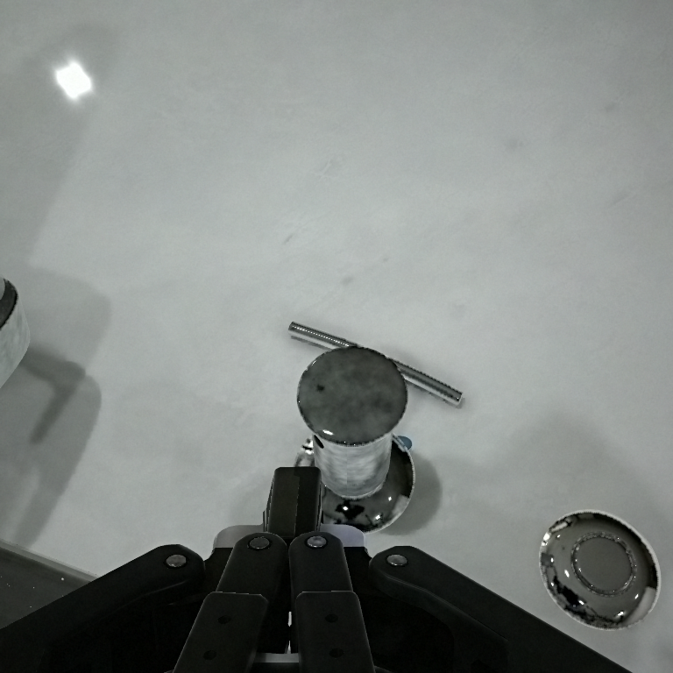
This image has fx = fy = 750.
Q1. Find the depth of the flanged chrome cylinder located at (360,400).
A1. About 25.2 cm from the camera.

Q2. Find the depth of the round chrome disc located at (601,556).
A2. About 29.4 cm from the camera.

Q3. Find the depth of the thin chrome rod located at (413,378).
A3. About 33.8 cm from the camera.

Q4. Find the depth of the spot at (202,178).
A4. About 41.2 cm from the camera.

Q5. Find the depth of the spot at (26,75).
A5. About 45.8 cm from the camera.

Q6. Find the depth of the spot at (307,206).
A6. About 40.0 cm from the camera.

